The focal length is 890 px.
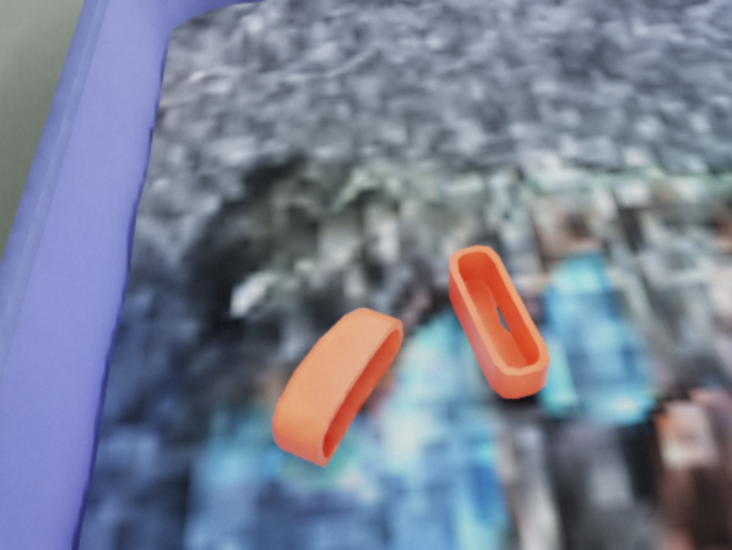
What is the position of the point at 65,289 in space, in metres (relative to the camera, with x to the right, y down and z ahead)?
(-0.062, 0.003, 0.184)

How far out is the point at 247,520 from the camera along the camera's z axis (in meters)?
0.16

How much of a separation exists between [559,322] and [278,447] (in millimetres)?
63

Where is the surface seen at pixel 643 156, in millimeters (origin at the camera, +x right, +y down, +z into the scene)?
(67, -29, 217)

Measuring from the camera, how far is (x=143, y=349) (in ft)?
0.61

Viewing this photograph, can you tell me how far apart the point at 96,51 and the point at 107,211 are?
51 millimetres

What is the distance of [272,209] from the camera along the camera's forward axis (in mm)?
214

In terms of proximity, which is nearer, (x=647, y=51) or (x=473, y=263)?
(x=473, y=263)

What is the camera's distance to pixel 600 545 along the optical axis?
0.509ft

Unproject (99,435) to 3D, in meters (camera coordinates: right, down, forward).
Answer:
(-0.053, 0.032, 0.176)

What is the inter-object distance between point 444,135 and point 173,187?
0.07 metres

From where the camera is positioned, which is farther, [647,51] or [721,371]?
[647,51]

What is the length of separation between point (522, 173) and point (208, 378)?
9.0cm

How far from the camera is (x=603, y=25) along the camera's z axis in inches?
10.14

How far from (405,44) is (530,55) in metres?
0.04

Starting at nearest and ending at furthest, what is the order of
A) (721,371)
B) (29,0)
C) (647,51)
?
(721,371) → (647,51) → (29,0)

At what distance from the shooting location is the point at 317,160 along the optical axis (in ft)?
0.74

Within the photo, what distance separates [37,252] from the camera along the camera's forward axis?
18.0 centimetres

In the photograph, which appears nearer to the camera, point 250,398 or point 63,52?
point 250,398

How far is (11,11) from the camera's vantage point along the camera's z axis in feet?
1.02

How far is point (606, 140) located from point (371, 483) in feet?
0.36

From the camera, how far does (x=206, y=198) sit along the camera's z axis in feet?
0.72

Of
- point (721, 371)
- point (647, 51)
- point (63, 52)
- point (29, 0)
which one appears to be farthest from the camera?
point (29, 0)
